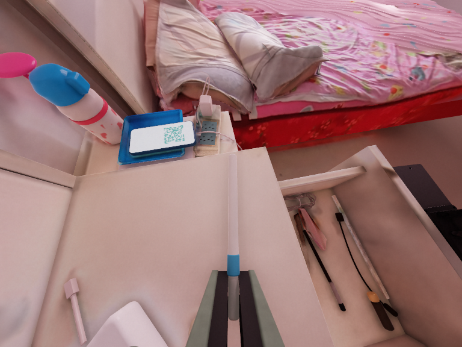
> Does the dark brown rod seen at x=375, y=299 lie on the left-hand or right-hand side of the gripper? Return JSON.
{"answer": "right"}
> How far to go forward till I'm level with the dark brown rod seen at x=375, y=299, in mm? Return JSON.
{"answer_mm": 135}
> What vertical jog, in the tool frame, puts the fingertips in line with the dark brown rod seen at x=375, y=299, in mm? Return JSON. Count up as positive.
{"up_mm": -120}
